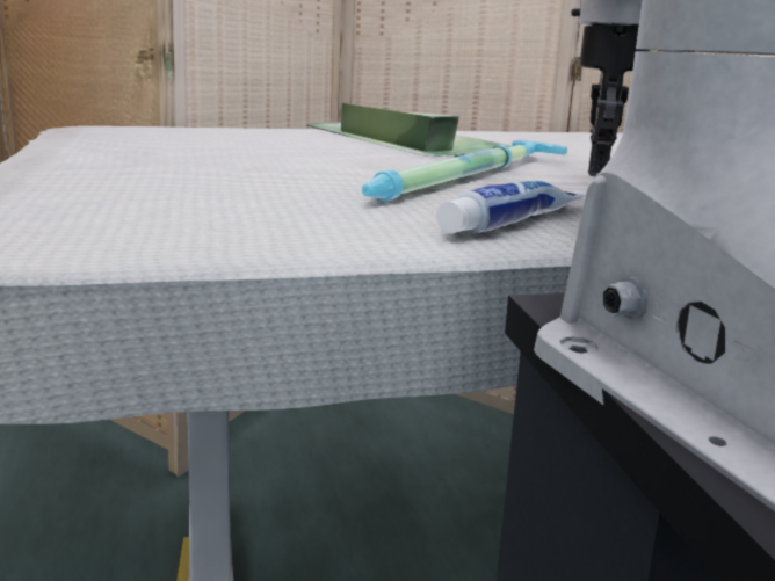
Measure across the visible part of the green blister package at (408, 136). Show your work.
True span: about 5.8 cm
Opposite edges: (407, 151), (411, 112)
Span in the image = sqrt((411 - 407)^2 + (151 - 112)^2) = 39 px
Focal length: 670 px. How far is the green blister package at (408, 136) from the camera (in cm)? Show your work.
Distance = focal length * true span / span in the image = 670 * 5.8 / 39 = 99.6 cm
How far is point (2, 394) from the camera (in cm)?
44.3
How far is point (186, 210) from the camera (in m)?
0.601
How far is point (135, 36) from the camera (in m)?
1.209
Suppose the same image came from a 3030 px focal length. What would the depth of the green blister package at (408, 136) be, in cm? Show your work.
Distance = focal length * true span / span in the image = 3030 * 5.8 / 39 = 450.6 cm
